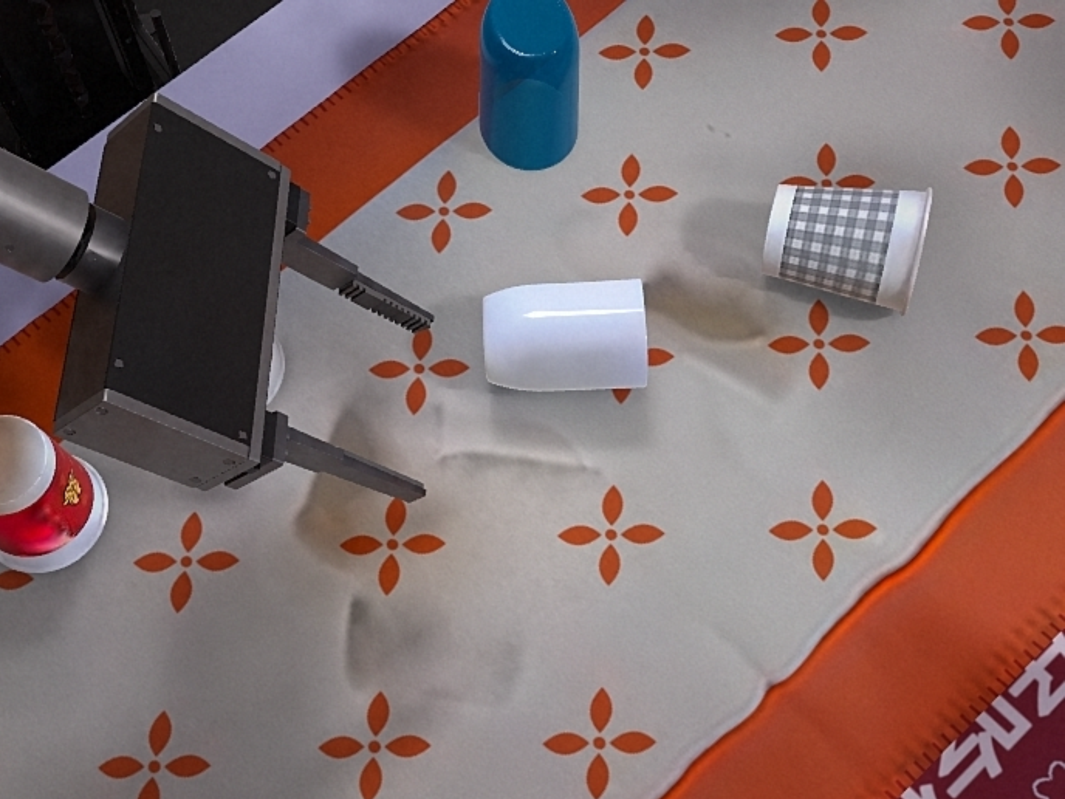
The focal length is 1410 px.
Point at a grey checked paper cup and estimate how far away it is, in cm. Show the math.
Pixel: (802, 246)
Opposite edges: (769, 222), (920, 252)
Apparent size = √((920 − 769)² + (252 − 222)²) = 154 px
True size ≈ 8.6 cm
Depth = focal length × true size / apparent size = 1410 × 8.6 / 154 = 78.7 cm
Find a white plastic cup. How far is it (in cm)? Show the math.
Pixel: (517, 341)
Opposite edges: (483, 341), (646, 332)
Apparent size = √((646 − 483)² + (341 − 332)²) = 163 px
True size ≈ 9.1 cm
Depth = focal length × true size / apparent size = 1410 × 9.1 / 163 = 78.7 cm
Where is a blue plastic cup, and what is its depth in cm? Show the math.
Pixel: (533, 54)
Opposite edges: (480, 83), (578, 85)
Apparent size = √((578 − 480)² + (85 − 83)²) = 98 px
True size ≈ 6.0 cm
Depth = focal length × true size / apparent size = 1410 × 6.0 / 98 = 86.3 cm
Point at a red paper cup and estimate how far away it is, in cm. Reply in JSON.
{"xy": [45, 530], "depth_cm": 76.8}
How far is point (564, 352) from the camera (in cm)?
78.8
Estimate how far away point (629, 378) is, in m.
0.797
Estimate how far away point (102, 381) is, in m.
0.569
